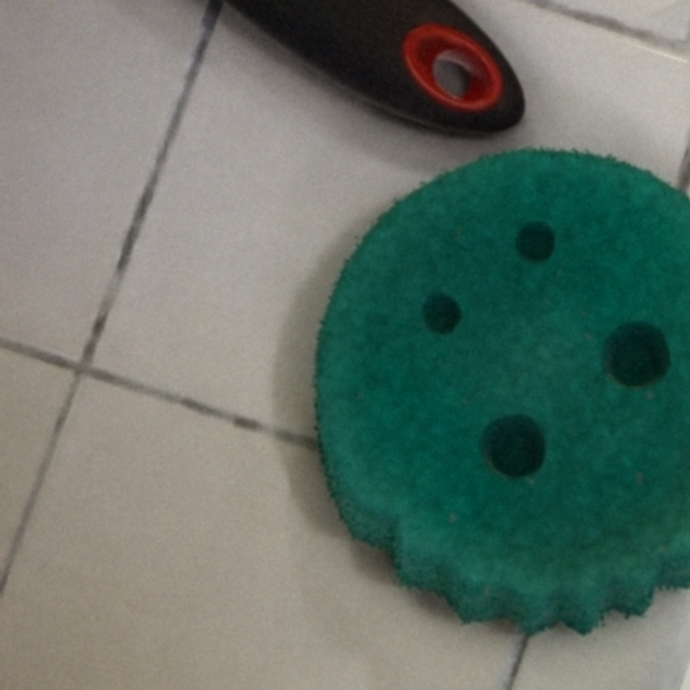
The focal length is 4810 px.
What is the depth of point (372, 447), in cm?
101.5
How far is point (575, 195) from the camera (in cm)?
102.8
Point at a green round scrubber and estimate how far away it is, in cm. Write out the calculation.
Location: (553, 406)
Edges: (509, 621), (583, 151)
Apparent span = √((583 - 509)² + (621 - 151)²) = 476 px
Physical span ≈ 10.2 cm
Distance = focal length · physical span / apparent span = 4810 · 10.2 / 476 = 103.1 cm
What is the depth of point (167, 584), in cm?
104.5
